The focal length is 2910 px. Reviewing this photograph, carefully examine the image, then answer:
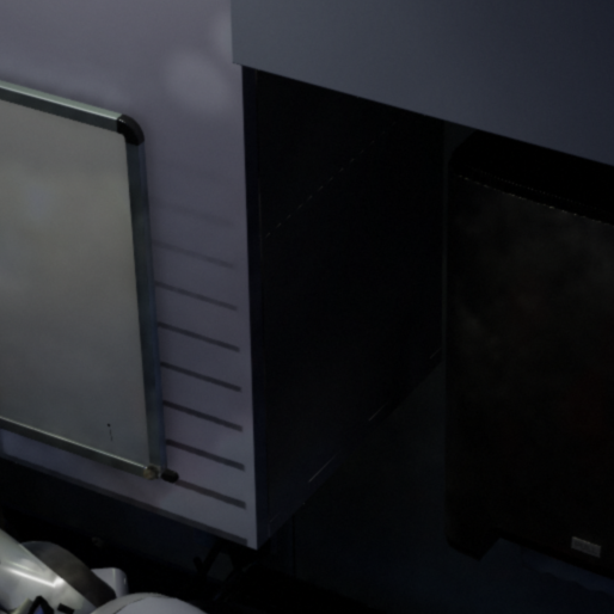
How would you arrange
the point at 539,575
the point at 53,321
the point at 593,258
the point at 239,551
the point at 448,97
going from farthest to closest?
the point at 239,551, the point at 539,575, the point at 53,321, the point at 593,258, the point at 448,97

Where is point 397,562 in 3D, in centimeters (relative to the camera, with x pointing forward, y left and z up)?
(289.1, -8.9, -25.3)

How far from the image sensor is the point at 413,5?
209.0 centimetres

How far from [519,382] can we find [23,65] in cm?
48.2

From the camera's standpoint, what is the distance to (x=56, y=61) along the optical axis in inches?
91.93

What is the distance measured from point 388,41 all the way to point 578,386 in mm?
392

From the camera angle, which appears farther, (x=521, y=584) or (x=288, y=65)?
(x=521, y=584)

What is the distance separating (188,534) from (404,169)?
2.108 ft

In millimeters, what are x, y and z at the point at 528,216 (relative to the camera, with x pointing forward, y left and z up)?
(2309, -176, 71)

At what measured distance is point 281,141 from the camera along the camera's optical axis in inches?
91.57

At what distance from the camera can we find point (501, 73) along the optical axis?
6.822 ft

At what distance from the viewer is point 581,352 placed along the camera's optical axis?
7.701ft

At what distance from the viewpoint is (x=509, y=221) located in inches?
91.44

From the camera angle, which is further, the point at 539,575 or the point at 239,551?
the point at 239,551

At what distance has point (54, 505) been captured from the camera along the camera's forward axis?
10.246ft

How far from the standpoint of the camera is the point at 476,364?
2.420 metres

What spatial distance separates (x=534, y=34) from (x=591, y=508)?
0.525m
